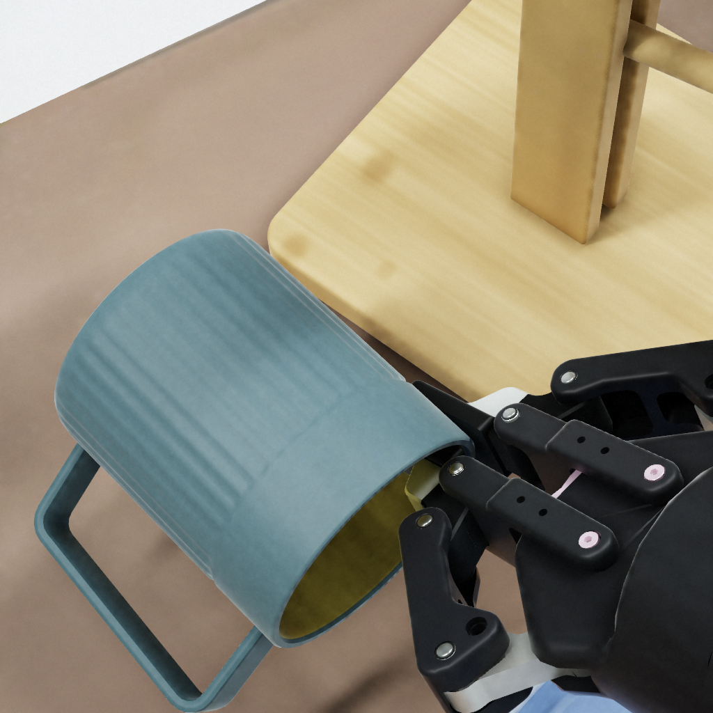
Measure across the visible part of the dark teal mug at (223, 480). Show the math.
Physical size ≈ 11.9 cm
Edge pixels: (73, 342), (360, 607)
Apparent size = √((360 - 73)² + (607 - 342)²) = 391 px
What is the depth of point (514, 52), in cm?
68.5
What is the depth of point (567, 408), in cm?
52.6
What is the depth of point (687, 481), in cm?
48.3
